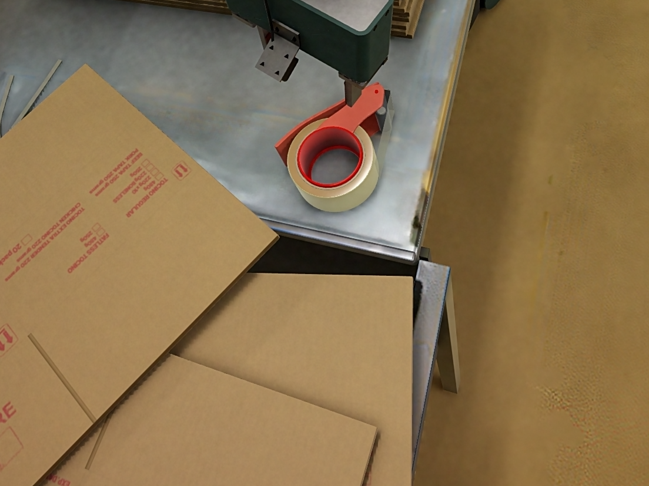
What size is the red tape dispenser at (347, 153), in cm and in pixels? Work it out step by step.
Physical size ≈ 13.3 cm
Opposite edges: (293, 183), (391, 130)
Apparent size = √((391 − 293)² + (183 − 130)²) = 111 px
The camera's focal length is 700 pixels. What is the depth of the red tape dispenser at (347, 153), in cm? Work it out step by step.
Distance from the camera = focal length × physical size ÷ apparent size = 700 × 13.3 ÷ 111 = 83.9 cm
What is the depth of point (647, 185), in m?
1.480
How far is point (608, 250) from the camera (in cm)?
143.8
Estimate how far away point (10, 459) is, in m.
0.677
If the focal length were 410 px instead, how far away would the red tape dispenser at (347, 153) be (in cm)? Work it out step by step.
Distance from the camera = focal length × physical size ÷ apparent size = 410 × 13.3 ÷ 111 = 49.1 cm
